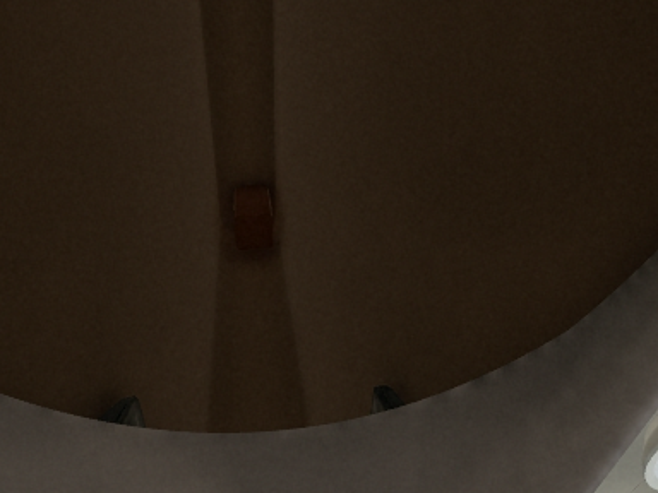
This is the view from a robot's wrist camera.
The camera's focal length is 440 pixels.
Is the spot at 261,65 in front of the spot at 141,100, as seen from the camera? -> no
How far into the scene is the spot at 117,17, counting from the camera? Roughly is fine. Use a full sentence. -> The image puts the spot at 117,17 at a depth of 11 cm.
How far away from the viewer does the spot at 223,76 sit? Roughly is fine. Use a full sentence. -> Looking through the camera, the spot at 223,76 is about 41 cm away.
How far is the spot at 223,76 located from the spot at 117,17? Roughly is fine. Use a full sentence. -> The direct distance between the spot at 223,76 and the spot at 117,17 works out to 31 cm.
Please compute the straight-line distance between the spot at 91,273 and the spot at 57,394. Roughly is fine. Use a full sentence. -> The spot at 57,394 lies at a distance from the spot at 91,273 of about 3 cm.
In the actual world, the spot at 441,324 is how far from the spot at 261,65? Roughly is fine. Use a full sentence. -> The estimated distance from the spot at 261,65 to the spot at 441,324 is 39 cm.
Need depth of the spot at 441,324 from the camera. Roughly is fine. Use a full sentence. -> In this image, the depth of the spot at 441,324 is roughly 7 cm.
